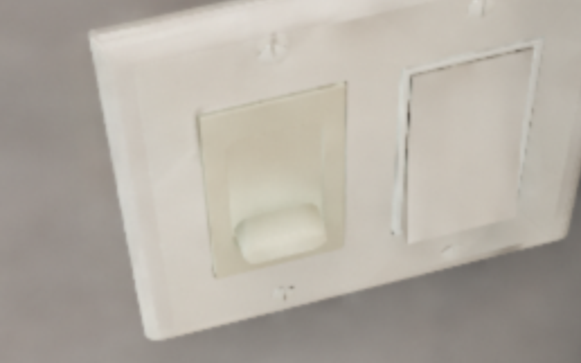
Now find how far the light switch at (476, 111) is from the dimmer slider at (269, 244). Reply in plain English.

The 3D distance between the dimmer slider at (269, 244) and the light switch at (476, 111) comes to 58 millimetres.

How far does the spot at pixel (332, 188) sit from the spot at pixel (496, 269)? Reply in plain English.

From the spot at pixel (496, 269) to the spot at pixel (332, 188) it is 86 millimetres.

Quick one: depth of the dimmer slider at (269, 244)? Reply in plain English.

The range from the camera to the dimmer slider at (269, 244) is 394 millimetres.

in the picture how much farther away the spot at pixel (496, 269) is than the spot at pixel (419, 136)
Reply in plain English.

In this image, the spot at pixel (496, 269) is behind the spot at pixel (419, 136) by roughly 75 millimetres.

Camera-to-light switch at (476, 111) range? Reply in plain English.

The depth at the light switch at (476, 111) is 384 millimetres.

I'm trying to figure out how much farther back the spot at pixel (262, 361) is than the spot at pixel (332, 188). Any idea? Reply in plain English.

The distance from the camera to the spot at pixel (262, 361) exceeds that to the spot at pixel (332, 188) by 73 millimetres.

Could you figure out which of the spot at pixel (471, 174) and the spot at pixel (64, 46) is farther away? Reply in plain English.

Depth comparison of the spot at pixel (471, 174) and the spot at pixel (64, 46): the farther is the spot at pixel (471, 174).

